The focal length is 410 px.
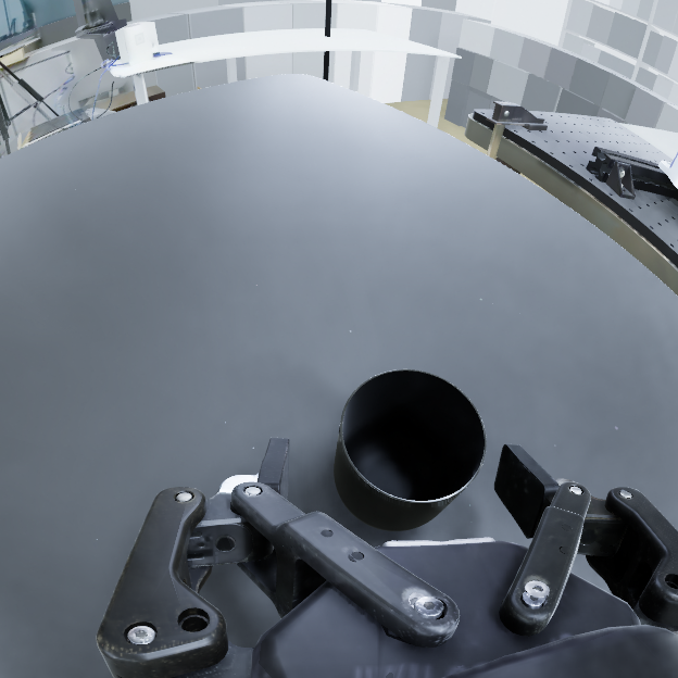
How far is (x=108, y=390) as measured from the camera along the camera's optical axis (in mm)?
197

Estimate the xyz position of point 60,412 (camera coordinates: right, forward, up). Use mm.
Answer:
(-150, 185, -38)

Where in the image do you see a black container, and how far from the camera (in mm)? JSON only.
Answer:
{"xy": [409, 432], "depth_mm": 183}

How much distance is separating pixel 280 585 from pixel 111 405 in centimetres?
14.9

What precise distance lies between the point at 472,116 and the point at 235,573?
1.933 ft

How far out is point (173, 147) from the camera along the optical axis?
1.304ft

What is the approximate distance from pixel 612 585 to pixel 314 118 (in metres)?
0.52

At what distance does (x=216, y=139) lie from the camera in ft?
1.34

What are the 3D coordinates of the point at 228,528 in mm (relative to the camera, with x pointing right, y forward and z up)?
(-29, 100, -51)

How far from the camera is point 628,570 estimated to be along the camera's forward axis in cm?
8.8

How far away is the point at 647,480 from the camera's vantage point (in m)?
0.18

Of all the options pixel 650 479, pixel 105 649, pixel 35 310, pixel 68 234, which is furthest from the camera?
pixel 68 234

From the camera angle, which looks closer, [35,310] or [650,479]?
[650,479]

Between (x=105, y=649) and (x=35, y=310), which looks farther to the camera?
(x=35, y=310)

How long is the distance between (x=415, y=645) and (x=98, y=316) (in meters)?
0.25

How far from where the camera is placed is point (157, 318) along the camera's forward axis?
23.3 centimetres

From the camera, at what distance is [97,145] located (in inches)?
16.31

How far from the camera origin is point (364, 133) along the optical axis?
438 mm
